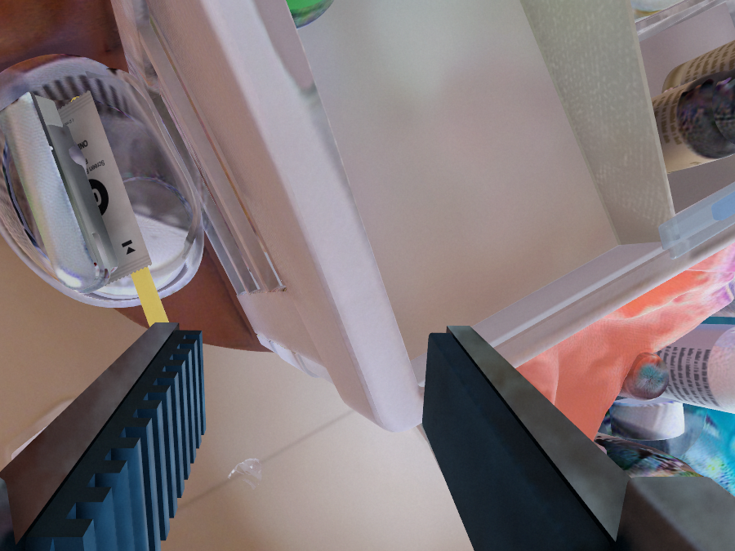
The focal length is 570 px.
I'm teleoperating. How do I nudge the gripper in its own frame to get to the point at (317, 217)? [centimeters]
Measured from the fingertips in the end effector's frame, the point at (317, 217) lies 0.1 cm to the right, 2.0 cm up and 4.0 cm forward.

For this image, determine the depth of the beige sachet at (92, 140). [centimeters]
By my estimate, the beige sachet is 29.4 cm from the camera.

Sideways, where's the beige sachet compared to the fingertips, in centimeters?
Measured left/right from the fingertips, the beige sachet sits 11.2 cm to the left.

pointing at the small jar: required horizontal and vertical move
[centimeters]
Getting the TCP in line with the small jar takes 17.9 cm to the right and 8.7 cm down.

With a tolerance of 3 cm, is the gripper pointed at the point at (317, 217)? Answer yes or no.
Yes.

